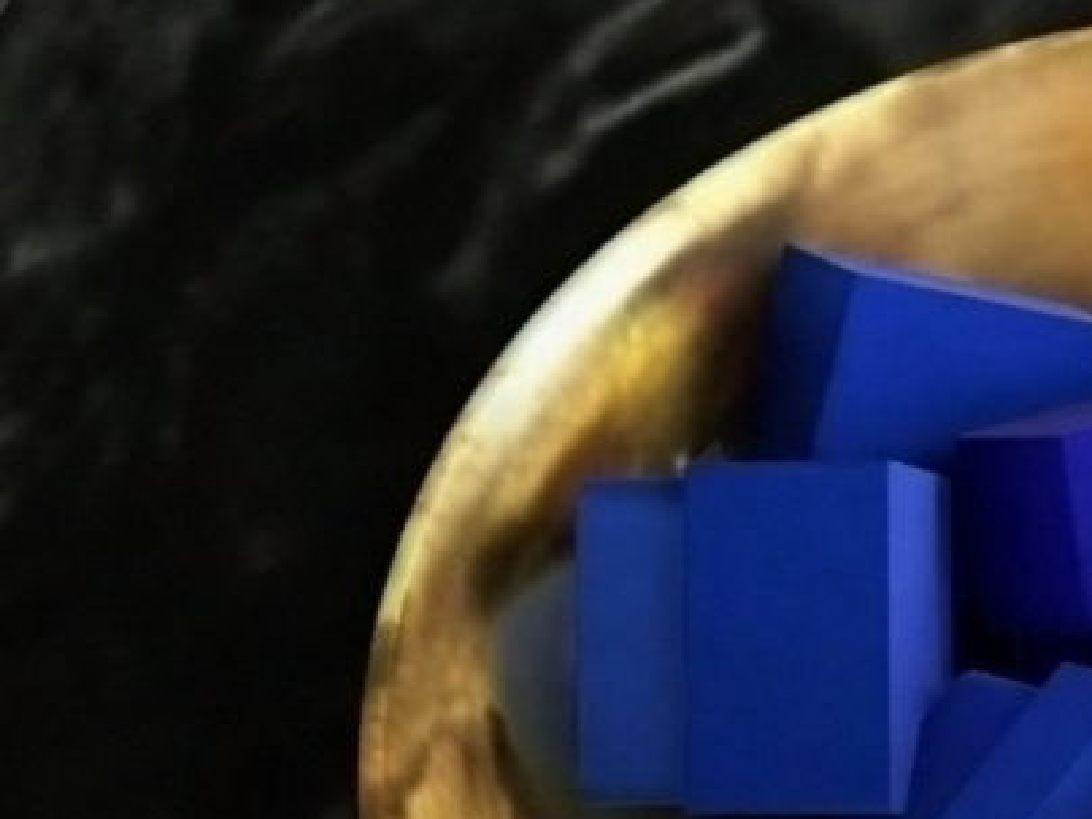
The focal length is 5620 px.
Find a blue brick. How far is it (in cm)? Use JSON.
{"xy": [755, 631], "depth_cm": 102.0}
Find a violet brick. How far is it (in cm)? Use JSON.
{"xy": [1050, 571], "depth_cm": 106.4}
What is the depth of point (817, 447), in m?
1.077
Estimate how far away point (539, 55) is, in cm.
124.0
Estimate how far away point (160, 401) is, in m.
1.169
